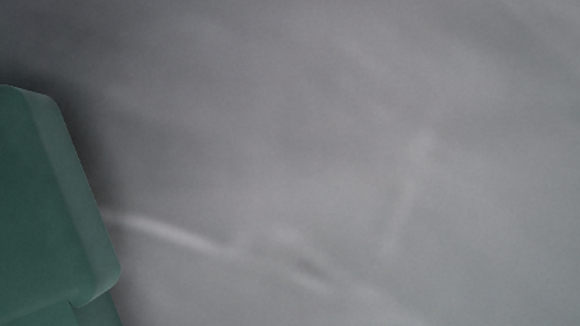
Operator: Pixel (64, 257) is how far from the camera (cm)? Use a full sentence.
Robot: The distance from the camera to pixel (64, 257) is 14.7 cm.
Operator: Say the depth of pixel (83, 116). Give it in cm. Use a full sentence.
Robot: The distance between the lens and pixel (83, 116) is 17.5 cm.
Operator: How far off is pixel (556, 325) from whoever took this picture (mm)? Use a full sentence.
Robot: Pixel (556, 325) is at a depth of 175 mm.
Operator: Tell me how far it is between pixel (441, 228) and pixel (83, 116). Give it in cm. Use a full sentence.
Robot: As the crow flies, pixel (441, 228) to pixel (83, 116) is 7.4 cm.
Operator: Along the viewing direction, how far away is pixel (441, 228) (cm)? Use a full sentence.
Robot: From the lens, pixel (441, 228) is about 17.5 cm away.
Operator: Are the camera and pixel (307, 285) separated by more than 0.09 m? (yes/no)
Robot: yes
